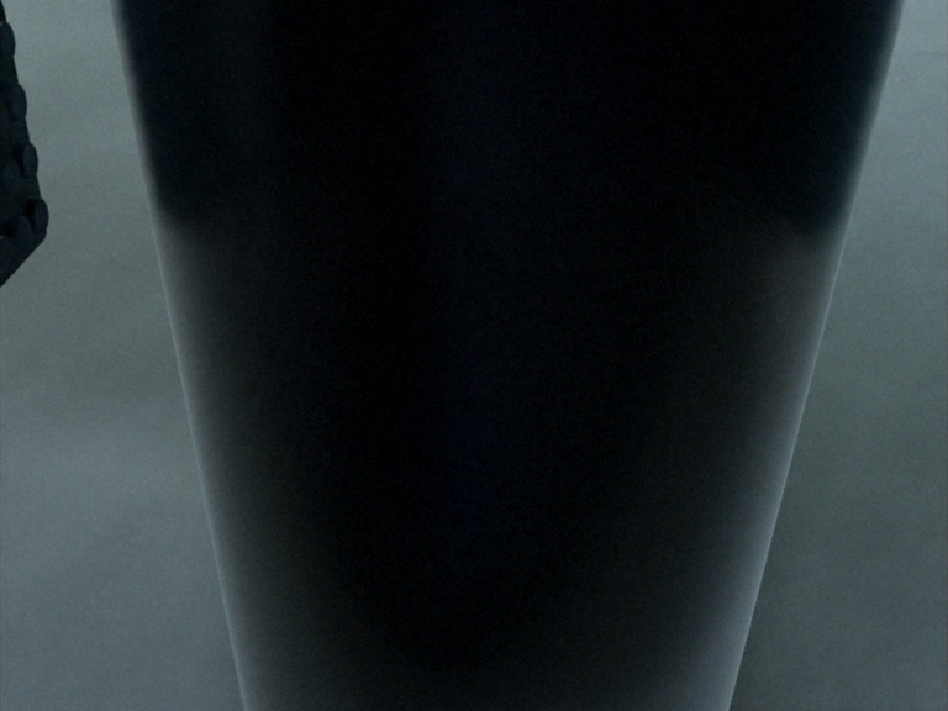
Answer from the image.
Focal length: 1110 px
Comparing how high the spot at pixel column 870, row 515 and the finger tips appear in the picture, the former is lower.
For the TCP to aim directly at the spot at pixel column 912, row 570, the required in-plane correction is 6.0 cm to the right and 7.6 cm down.
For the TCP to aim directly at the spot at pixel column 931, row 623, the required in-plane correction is 6.0 cm to the right and 7.8 cm down.
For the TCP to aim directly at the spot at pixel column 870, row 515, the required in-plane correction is 5.7 cm to the right and 7.5 cm down.
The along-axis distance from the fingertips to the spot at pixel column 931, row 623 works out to 1.0 cm.
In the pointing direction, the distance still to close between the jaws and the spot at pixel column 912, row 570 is 2.0 cm.
